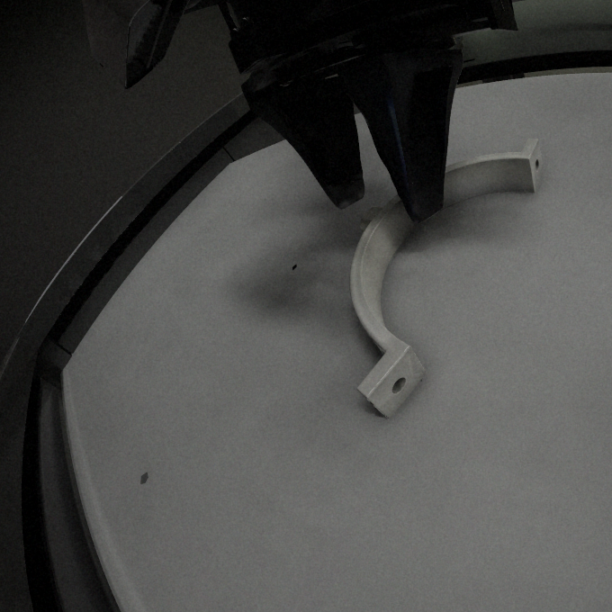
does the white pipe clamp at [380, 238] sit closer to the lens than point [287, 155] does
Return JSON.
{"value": true}
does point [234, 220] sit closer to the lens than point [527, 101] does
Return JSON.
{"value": false}
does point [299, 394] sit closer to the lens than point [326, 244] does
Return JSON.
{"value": true}
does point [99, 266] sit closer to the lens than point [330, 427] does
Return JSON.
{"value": false}
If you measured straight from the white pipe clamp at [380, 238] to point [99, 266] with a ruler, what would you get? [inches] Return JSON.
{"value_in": 19.5}
